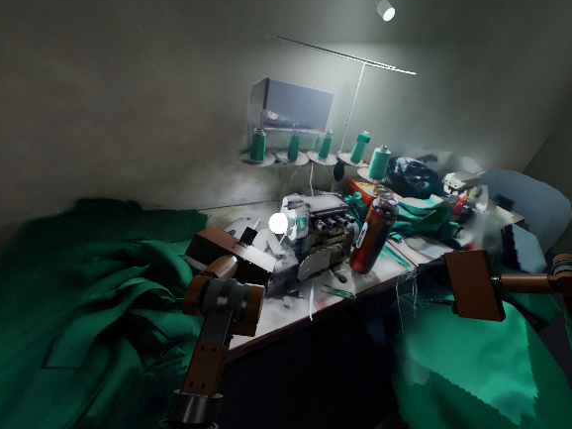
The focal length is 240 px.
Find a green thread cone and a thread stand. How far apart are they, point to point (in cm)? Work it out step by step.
Green thread cone: pixel (256, 155), depth ≈ 86.0 cm
Thread stand: pixel (244, 157), depth ≈ 88.9 cm
Gap in the image plane ≈ 5.1 cm
Depth gap = 88.9 - 86.0 = 2.9 cm
Total distance = √(gap in the image plane² + depth gap²) = √(5.1² + 2.9²) = 5.9 cm
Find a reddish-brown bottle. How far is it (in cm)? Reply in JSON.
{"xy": [382, 229], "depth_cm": 71.3}
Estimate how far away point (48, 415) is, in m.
0.357
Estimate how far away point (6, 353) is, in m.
0.387
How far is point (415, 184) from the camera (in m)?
1.250
